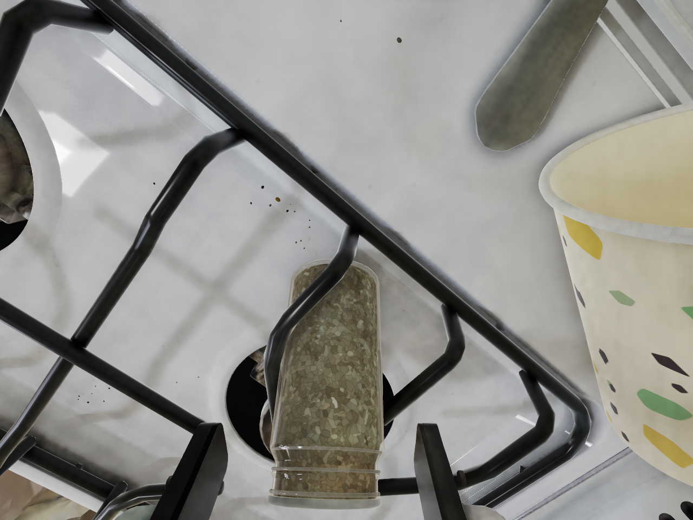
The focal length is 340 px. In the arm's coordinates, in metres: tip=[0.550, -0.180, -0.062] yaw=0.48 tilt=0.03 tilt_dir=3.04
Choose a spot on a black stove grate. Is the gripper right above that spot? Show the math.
Black stove grate: at (14, 41)
Where the gripper would land: (328, 363)
Offset right in the image ≈ -0.084 m
Offset up in the image ≈ 0.127 m
Image right, in the arm's axes = (cos(yaw), sin(yaw)) = (cos(0.48), sin(0.48)) = (0.887, 0.462)
Image up, in the arm's axes = (-sin(yaw), cos(yaw)) = (-0.462, 0.887)
Move = offset right * image right + offset up * image up = -0.084 * (0.887, 0.462) + 0.127 * (-0.462, 0.887) = (-0.133, 0.074) m
Target = tip + move = (0.550, -0.180) + (-0.133, 0.074) = (0.417, -0.106) m
Distance to move = sqrt((-0.133)^2 + 0.074^2) = 0.152 m
Lined up (within 0.02 m)? 0.152 >= 0.02, so no
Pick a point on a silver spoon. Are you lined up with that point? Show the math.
Silver spoon: at (529, 84)
Where the gripper would land: (328, 363)
Offset right in the image ≈ 0.069 m
Offset up in the image ≈ 0.118 m
Image right, in the arm's axes = (cos(yaw), sin(yaw)) = (cos(0.48), sin(0.48)) = (0.887, 0.462)
Image up, in the arm's axes = (-sin(yaw), cos(yaw)) = (-0.462, 0.887)
Move = offset right * image right + offset up * image up = 0.069 * (0.887, 0.462) + 0.118 * (-0.462, 0.887) = (0.007, 0.137) m
Target = tip + move = (0.550, -0.180) + (0.007, 0.137) = (0.557, -0.043) m
Distance to move = sqrt(0.007^2 + 0.137^2) = 0.137 m
Lined up (within 0.02 m)? 0.137 >= 0.02, so no
